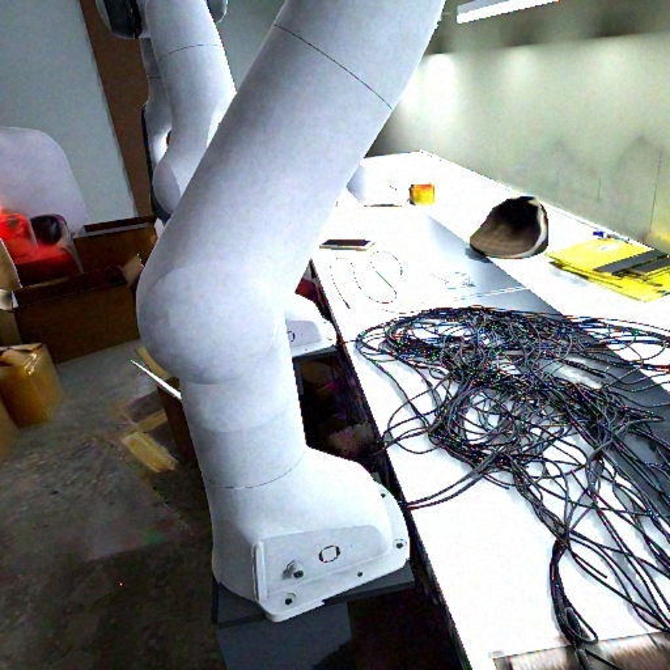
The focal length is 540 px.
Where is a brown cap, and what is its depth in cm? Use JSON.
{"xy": [511, 237], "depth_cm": 138.1}
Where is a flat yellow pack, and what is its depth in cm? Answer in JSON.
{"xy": [613, 261], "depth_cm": 117.9}
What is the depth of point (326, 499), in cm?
55.2
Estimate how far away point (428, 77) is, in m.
2.729
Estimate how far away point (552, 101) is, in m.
1.659
